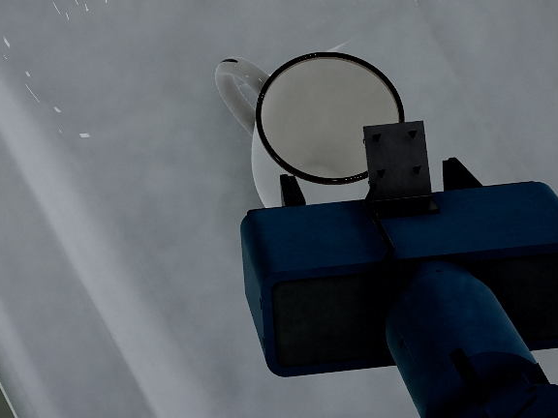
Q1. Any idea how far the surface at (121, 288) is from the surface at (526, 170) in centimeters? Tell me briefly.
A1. Best guess: 23.9 centimeters.

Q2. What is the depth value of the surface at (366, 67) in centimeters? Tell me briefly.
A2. Around 111.1 centimeters.

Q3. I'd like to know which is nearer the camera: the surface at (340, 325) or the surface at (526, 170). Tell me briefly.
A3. The surface at (340, 325), I think.

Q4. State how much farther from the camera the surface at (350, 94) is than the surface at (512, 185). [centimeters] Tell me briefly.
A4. Depth difference is 19.3 centimeters.

